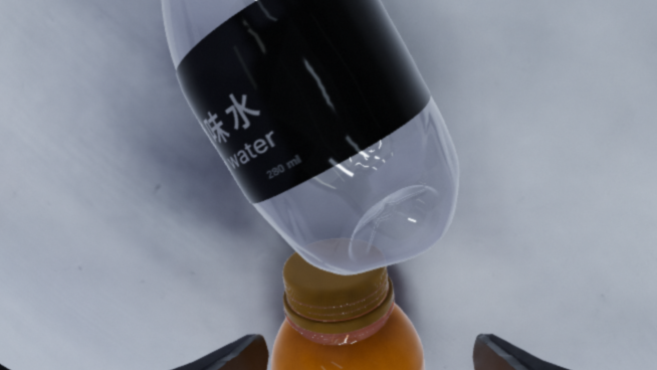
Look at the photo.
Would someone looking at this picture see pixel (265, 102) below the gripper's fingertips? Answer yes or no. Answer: No.
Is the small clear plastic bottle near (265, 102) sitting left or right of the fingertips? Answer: To grasp the small clear plastic bottle near (265, 102), the jaws have to slide left.
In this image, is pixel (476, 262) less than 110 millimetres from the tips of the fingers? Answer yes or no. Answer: yes
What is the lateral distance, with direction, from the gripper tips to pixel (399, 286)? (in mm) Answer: The off-center distance of pixel (399, 286) from the gripper centerline is 14 millimetres to the right.
